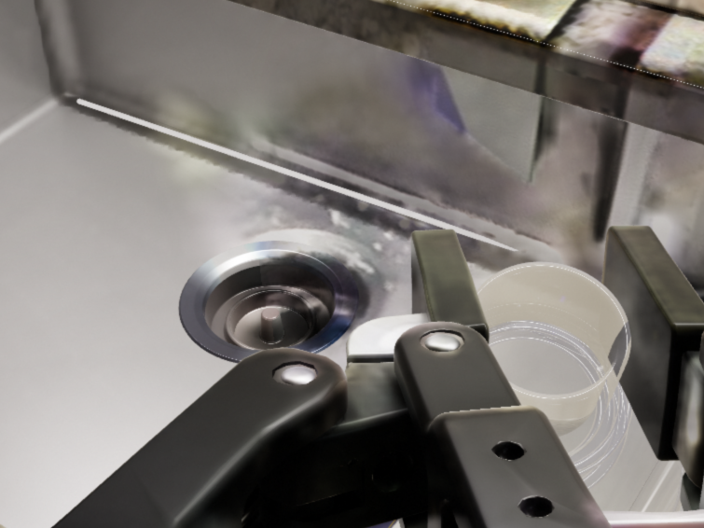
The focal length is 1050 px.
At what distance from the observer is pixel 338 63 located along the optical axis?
686 mm

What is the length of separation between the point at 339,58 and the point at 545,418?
1.953 feet

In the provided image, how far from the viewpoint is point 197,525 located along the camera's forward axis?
0.10 m

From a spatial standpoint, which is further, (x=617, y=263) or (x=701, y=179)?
(x=701, y=179)

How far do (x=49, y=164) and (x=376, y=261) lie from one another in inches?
10.54

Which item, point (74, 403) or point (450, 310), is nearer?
point (450, 310)

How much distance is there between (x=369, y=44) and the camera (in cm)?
66.2

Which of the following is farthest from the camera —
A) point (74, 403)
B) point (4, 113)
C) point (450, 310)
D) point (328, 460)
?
point (4, 113)

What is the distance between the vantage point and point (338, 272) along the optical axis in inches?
27.24

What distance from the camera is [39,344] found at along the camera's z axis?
64.6 cm

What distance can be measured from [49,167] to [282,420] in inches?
27.85

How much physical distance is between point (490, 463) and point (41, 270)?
2.090 ft

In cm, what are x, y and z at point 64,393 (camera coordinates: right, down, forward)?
(-16.9, 7.6, 61.6)

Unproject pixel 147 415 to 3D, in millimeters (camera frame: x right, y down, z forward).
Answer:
(-118, 87, 602)

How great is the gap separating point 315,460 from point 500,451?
2.8cm

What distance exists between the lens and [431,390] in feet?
0.39

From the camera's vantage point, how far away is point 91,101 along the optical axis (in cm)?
84.7

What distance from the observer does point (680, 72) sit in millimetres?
549

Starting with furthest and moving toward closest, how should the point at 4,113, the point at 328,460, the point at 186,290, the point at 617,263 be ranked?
the point at 4,113
the point at 186,290
the point at 617,263
the point at 328,460

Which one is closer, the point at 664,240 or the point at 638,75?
the point at 638,75

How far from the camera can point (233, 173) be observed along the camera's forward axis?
0.77 meters

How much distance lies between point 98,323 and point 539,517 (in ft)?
1.95

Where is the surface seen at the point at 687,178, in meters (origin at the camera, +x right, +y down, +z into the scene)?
(0.190, -0.048, 0.592)
